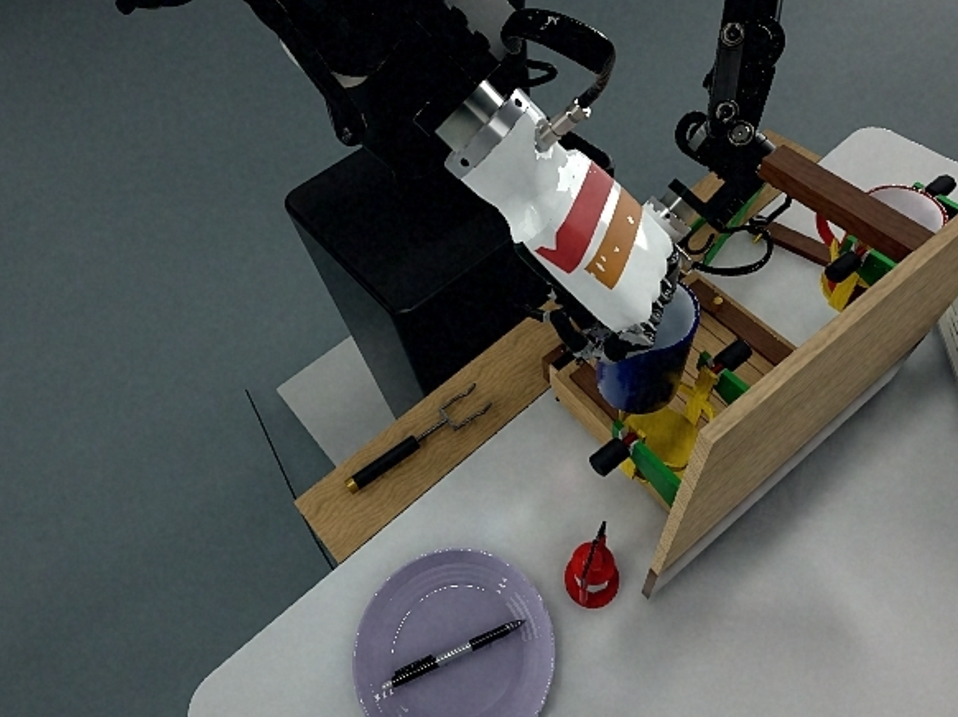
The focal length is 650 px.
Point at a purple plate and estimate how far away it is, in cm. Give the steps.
Pixel: (478, 716)
Edges: (352, 658), (554, 658)
Span in the image = 554 - 352 = 202 px
Actual span ≈ 19.7 cm
Depth = focal length × actual span / span in the image = 650 × 19.7 / 202 = 63.4 cm
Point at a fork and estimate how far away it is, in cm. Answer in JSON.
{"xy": [358, 481], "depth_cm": 75.2}
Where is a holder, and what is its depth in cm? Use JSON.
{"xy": [843, 263], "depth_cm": 55.1}
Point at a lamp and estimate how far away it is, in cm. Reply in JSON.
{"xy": [591, 581], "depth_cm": 61.5}
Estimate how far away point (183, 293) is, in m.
1.927
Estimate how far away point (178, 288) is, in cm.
194.0
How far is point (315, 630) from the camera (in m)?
0.686
